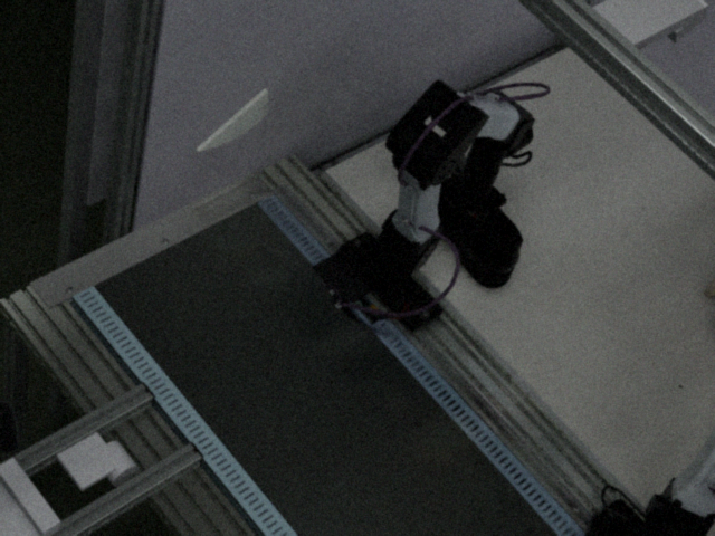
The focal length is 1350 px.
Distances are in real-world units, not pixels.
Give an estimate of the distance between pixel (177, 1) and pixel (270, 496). 0.73m.
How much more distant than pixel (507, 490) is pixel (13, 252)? 0.99m.
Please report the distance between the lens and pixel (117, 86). 2.12m.
